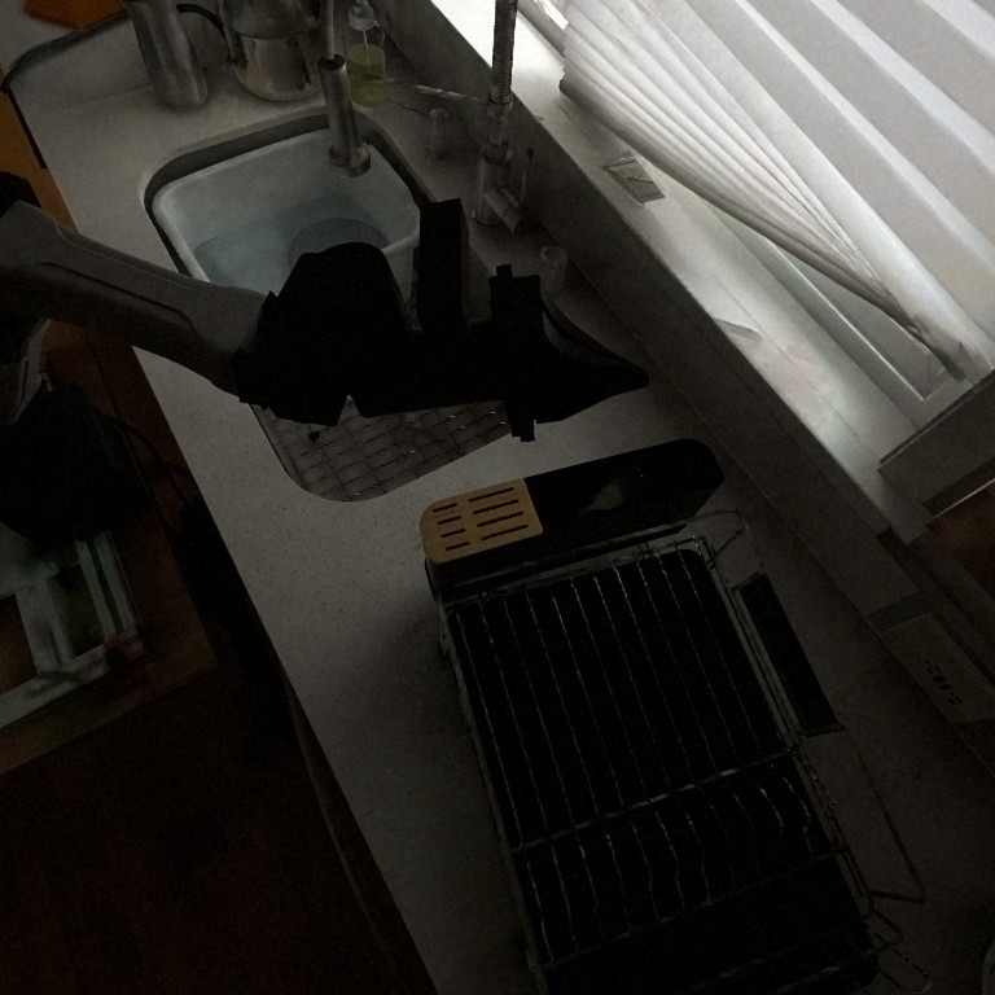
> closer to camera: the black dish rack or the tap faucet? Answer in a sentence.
Of the black dish rack and the tap faucet, the one in front from the camera's view is the black dish rack.
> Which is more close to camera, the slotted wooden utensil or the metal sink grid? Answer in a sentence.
Checking the slotted wooden utensil against the metal sink grid, the one with less depth is the slotted wooden utensil.
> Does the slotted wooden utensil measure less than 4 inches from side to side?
Yes.
